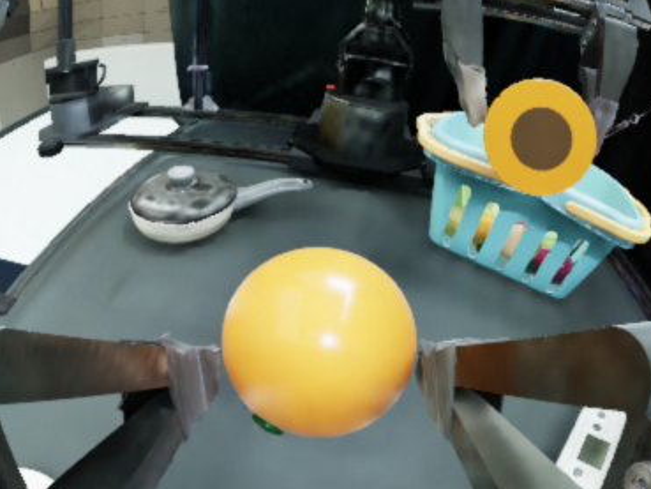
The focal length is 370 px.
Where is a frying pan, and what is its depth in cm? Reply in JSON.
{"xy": [247, 195], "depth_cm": 37.6}
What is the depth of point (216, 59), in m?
0.58
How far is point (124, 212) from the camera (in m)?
0.37
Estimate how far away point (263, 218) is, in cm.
39.7
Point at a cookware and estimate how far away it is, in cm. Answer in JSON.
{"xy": [180, 198], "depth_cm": 32.7}
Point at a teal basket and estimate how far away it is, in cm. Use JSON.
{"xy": [590, 202], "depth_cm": 26.1}
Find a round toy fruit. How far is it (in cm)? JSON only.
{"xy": [321, 309], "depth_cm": 8.3}
